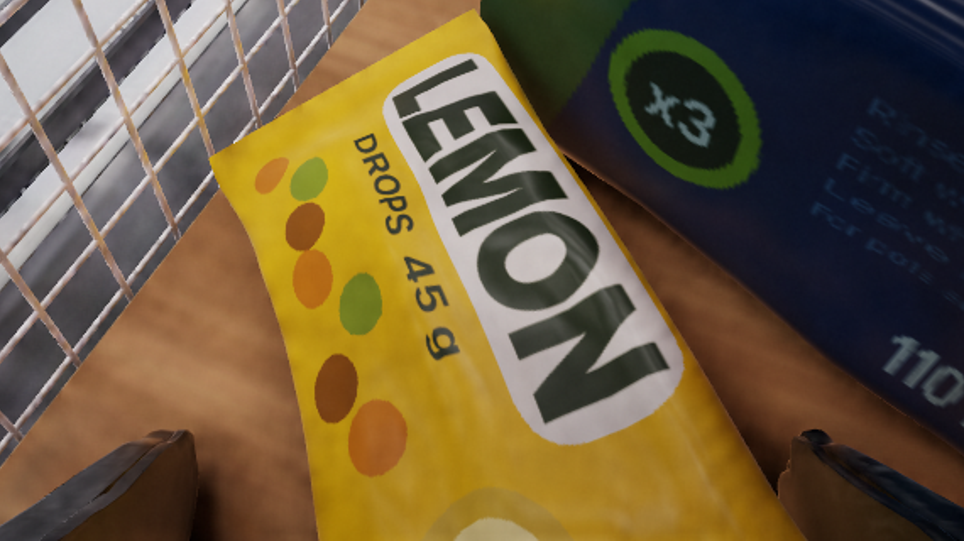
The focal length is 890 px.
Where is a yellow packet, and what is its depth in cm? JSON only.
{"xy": [413, 289], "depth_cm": 11.1}
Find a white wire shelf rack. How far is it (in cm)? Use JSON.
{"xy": [171, 362], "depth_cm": 13.7}
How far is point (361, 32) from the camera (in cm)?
17.8
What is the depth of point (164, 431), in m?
0.119
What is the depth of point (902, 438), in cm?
13.0
